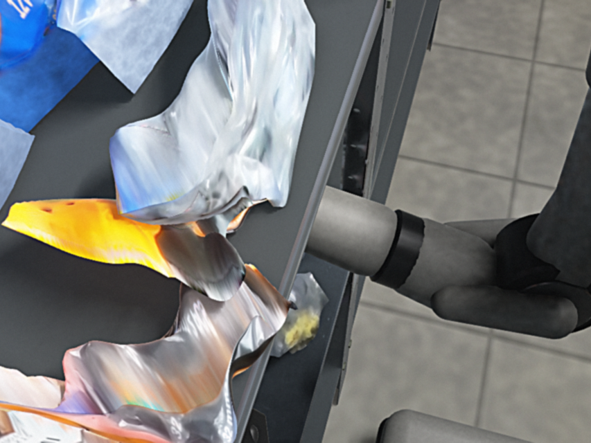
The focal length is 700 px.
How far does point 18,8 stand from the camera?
1.307 feet

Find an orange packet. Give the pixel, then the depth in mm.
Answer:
[91, 222], 361 mm

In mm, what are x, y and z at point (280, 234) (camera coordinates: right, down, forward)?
(-9, 8, 417)

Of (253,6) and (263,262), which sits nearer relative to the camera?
(263,262)

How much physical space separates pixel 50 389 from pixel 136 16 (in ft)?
0.784

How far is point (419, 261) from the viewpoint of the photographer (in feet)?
1.824

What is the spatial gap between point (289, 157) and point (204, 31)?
0.140m

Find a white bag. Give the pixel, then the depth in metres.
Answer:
(236, 122), 0.391 metres

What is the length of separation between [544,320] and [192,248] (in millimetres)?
304

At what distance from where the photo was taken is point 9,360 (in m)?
0.375

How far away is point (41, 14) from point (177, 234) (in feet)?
0.514

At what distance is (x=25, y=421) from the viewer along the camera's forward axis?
30.3cm

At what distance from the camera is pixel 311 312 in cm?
79.4

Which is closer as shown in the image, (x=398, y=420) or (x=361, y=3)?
(x=361, y=3)

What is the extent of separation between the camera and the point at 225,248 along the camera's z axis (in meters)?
0.348

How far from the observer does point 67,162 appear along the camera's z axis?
452mm

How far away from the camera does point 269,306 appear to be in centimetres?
37.9

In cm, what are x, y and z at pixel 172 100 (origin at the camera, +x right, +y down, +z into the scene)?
(-8.4, -8.3, 48.1)

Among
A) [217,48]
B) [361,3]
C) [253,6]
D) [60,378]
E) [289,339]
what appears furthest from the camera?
[289,339]
